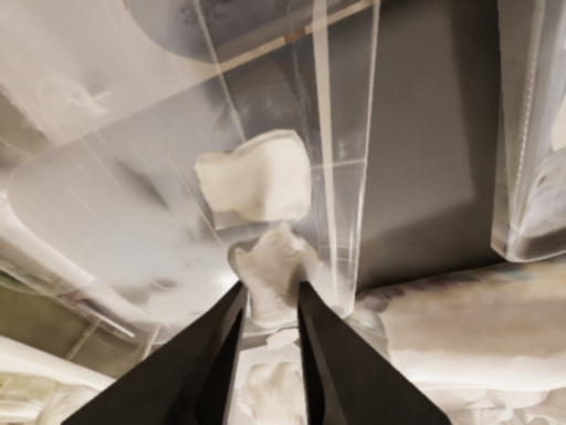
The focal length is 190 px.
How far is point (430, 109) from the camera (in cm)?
13.0
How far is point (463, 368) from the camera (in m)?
0.17
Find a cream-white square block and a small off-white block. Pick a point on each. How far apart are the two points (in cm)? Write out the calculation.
Cream-white square block: pixel (241, 196), depth ≈ 12.0 cm
Small off-white block: pixel (274, 261), depth ≈ 8.6 cm
Offset across the image ≈ 3.9 cm
Depth offset = 12.0 − 8.6 = 3.4 cm
Distance = √(offset across the image² + depth offset²) = √(3.9² + 3.4²) = 5.2 cm
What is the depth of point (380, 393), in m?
0.04
